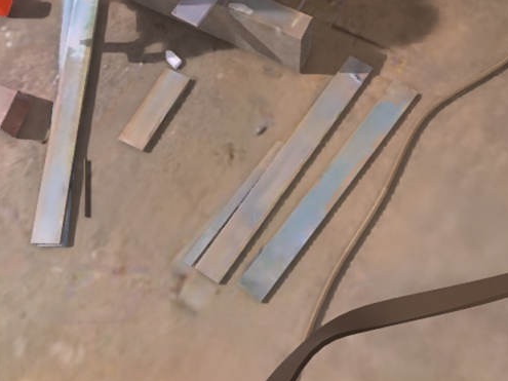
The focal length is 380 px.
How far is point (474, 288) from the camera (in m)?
0.279
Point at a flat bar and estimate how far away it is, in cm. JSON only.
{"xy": [66, 138], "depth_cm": 67.0}
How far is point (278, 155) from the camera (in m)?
0.655
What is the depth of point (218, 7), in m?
0.630
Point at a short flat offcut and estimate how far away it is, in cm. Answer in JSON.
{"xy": [132, 131], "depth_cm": 67.2}
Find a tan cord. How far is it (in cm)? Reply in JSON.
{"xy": [317, 309], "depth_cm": 59.7}
